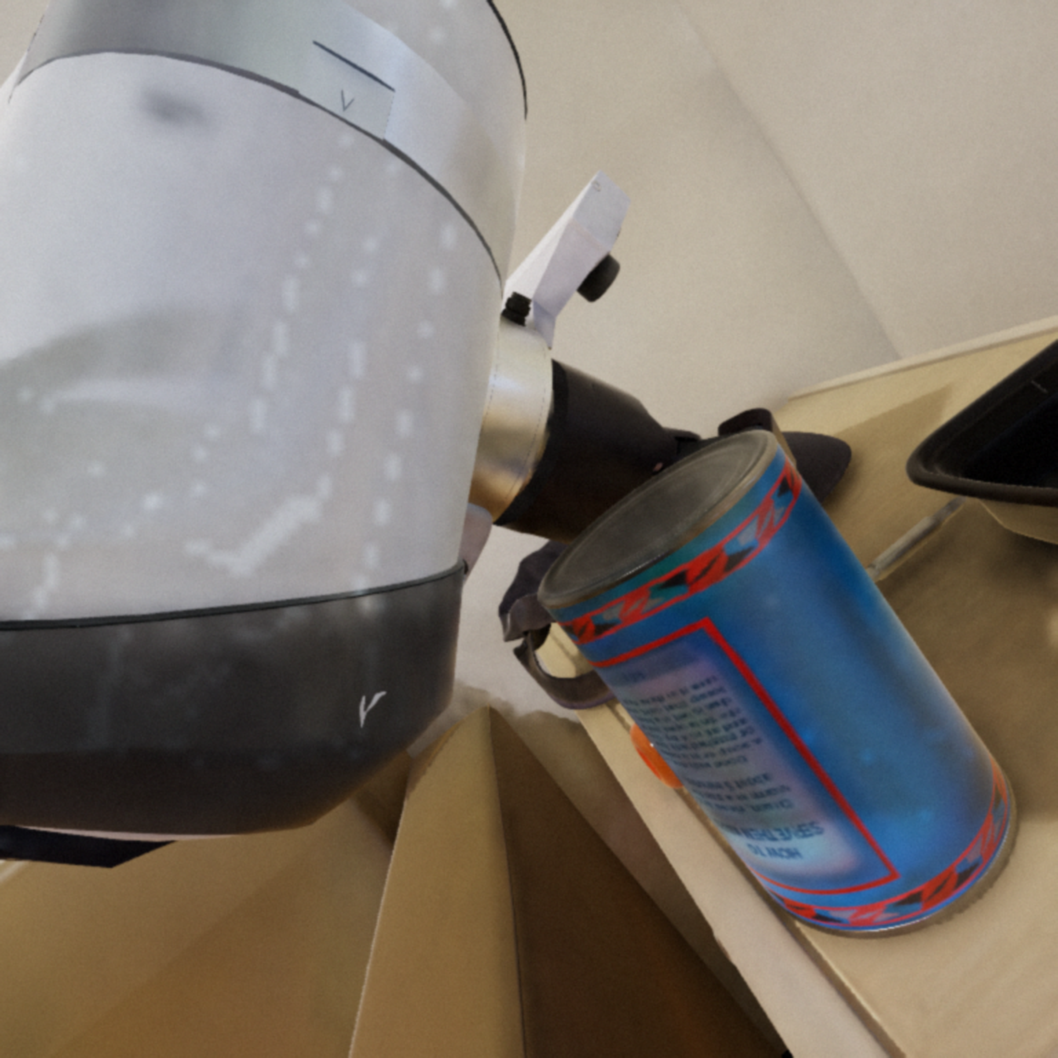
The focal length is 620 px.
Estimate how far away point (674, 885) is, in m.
0.703
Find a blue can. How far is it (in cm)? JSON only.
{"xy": [721, 623], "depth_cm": 13.4}
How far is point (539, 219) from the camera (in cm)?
62.5
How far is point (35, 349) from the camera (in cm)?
7.8
